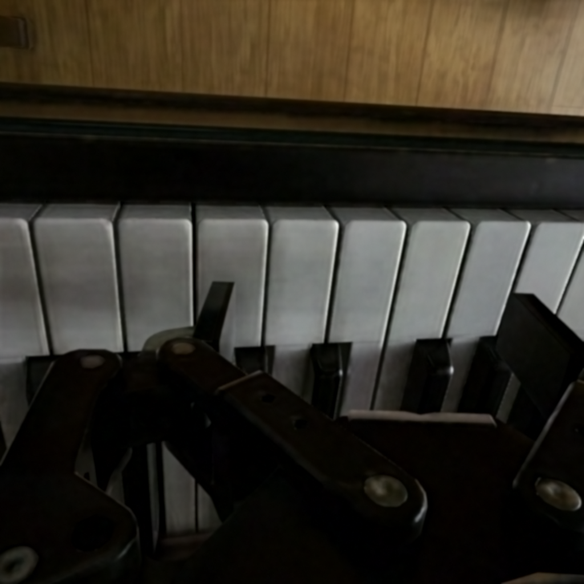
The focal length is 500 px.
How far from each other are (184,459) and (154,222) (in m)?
0.07

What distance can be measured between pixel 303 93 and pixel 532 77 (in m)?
0.44

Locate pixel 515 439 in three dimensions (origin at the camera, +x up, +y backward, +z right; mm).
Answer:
(-28, -94, 42)

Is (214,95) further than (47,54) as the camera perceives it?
No

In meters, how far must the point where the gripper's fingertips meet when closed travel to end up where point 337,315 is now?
0.01

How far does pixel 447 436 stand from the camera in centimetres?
9.3

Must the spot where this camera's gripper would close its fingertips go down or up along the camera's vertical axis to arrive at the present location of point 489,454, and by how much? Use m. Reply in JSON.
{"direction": "down", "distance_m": 0.026}

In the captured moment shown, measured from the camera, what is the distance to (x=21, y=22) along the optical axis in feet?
2.27

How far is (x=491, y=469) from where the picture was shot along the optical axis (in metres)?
0.09

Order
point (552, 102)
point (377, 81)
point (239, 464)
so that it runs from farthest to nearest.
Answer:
point (552, 102)
point (377, 81)
point (239, 464)

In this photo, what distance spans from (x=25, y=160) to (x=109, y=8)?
2.436 ft

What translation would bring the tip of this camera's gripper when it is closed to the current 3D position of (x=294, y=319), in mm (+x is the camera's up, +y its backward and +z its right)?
(-7, -6, -23)

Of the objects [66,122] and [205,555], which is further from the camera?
[66,122]

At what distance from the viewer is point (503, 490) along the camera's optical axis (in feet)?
0.27

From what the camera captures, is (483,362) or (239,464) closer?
(239,464)

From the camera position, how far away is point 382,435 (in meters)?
0.09

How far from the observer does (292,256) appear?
0.17 m

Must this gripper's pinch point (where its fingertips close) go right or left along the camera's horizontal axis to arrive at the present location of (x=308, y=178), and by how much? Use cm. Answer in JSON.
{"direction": "left", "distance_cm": 1.9}

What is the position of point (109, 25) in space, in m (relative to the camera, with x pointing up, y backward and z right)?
(0.408, -0.765, -0.280)

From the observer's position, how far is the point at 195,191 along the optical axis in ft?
0.55

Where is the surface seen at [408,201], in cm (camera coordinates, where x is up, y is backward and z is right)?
(3.4, -18.5, 4.3)

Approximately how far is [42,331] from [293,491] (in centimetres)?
11.7

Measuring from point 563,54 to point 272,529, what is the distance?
43.15 inches

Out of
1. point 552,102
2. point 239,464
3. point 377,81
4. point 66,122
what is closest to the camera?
point 239,464

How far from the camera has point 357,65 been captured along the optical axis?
2.825 ft

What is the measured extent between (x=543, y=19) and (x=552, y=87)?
0.403 ft

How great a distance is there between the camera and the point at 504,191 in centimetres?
19.1
